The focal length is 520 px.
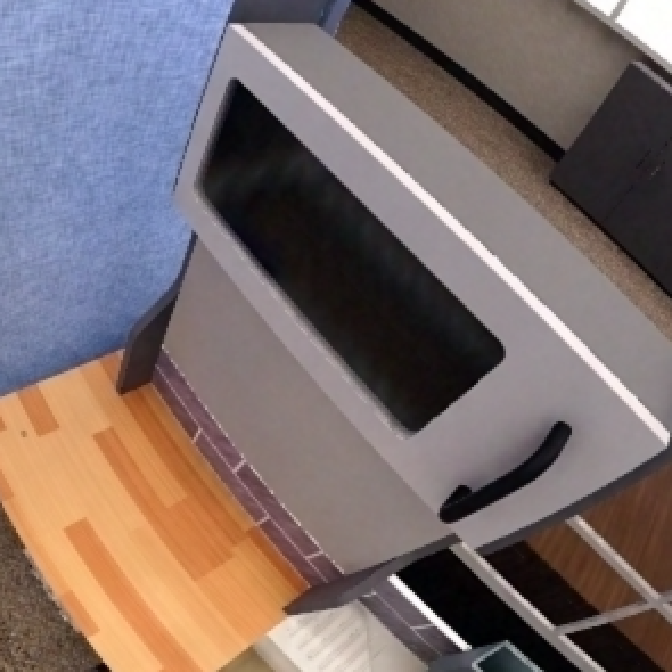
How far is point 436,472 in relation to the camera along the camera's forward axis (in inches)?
11.76

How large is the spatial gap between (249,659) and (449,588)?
299mm

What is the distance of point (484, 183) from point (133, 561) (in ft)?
1.701

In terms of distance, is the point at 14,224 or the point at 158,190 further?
the point at 158,190

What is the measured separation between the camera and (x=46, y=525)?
49.6 cm

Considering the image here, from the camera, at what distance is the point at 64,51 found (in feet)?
0.939

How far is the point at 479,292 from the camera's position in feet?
0.753

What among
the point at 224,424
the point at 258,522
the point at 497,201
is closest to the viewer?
the point at 497,201

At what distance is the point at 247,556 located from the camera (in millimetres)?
580

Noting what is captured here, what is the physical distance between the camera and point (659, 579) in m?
0.593

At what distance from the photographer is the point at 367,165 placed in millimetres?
239

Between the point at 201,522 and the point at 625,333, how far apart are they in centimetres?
50.4

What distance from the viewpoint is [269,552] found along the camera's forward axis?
59.5 cm

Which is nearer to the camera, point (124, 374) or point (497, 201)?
point (497, 201)

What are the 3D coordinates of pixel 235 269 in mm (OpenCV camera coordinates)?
(-67, -43, 346)

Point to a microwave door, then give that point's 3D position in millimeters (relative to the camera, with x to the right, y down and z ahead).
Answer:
(440,404), at (56, 38, 279)

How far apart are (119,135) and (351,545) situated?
1.406ft

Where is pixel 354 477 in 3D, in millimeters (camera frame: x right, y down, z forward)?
(15, 119, 430)
